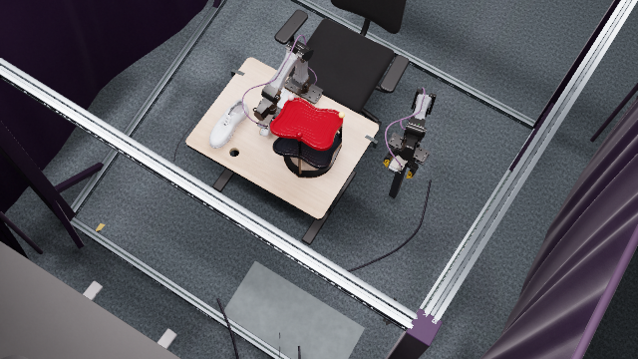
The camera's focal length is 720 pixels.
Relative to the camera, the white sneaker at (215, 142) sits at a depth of 3.52 m.
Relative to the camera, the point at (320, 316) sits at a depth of 3.85 m.
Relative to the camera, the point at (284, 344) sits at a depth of 3.79 m.
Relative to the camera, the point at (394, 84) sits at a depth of 3.73 m.
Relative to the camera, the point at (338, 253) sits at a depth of 3.99 m.
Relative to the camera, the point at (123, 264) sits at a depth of 3.94 m.
